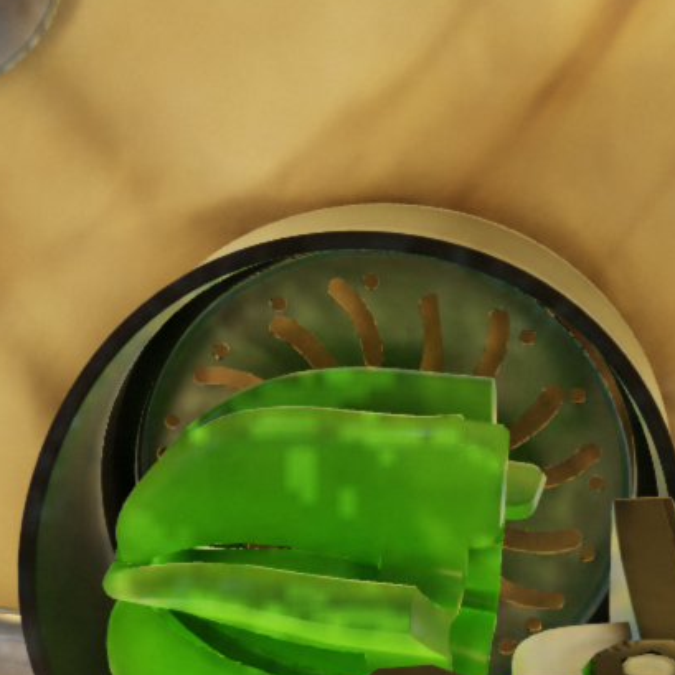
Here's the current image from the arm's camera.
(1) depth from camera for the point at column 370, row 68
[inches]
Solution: 7.8 inches
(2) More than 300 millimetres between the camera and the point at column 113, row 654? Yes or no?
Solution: no
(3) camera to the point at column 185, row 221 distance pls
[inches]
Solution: 8.2 inches
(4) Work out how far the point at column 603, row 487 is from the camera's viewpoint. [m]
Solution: 0.205 metres
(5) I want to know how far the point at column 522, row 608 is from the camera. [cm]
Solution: 21.1 centimetres
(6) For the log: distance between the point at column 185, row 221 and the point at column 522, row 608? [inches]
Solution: 2.9 inches
